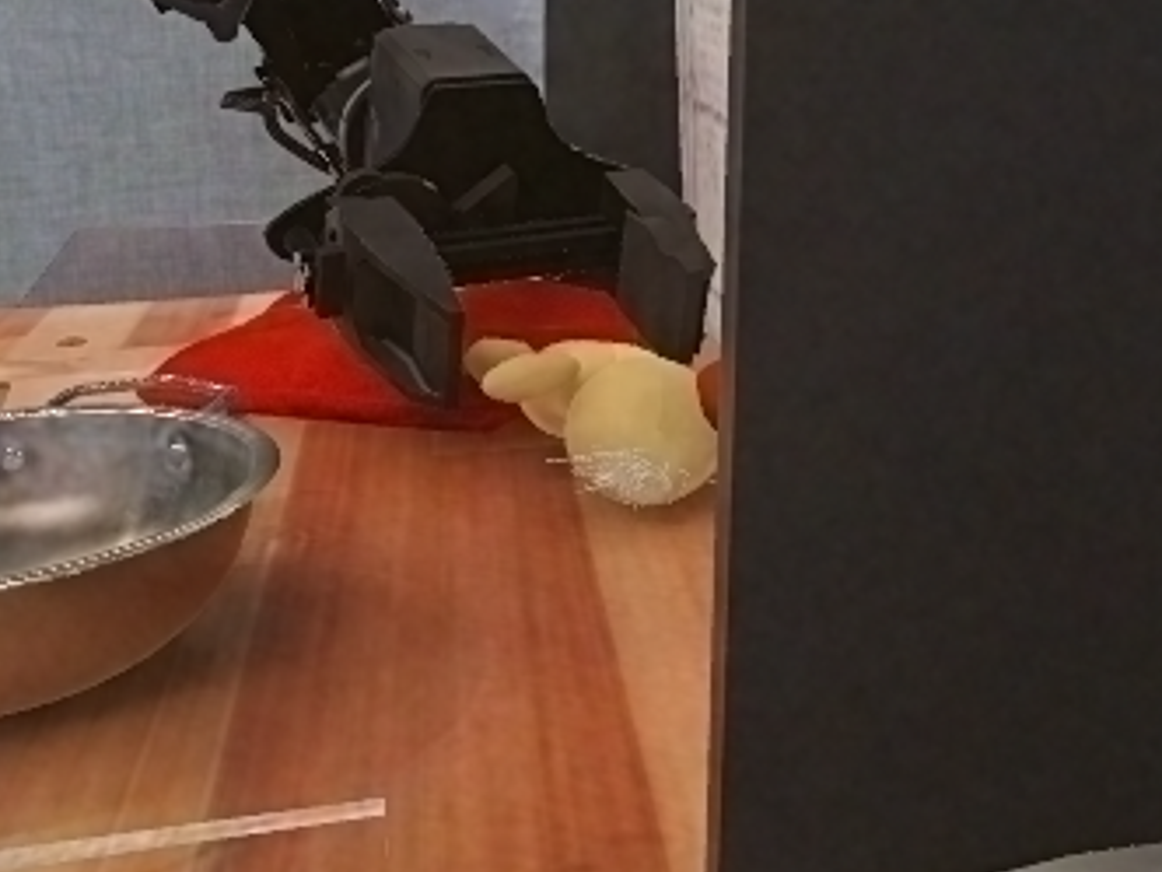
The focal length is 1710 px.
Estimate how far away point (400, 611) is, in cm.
29.7
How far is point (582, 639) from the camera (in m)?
0.284
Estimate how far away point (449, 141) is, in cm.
40.6
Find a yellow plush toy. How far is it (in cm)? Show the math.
Pixel: (649, 414)
Endpoints: (588, 489), (594, 339)
Size in the image = sqrt((594 - 588)^2 + (489 - 339)^2) = 150 px
Actual size: about 3.2 cm
Distance from the camera = focal length * actual size / size in the image = 1710 * 3.2 / 150 = 36.5 cm
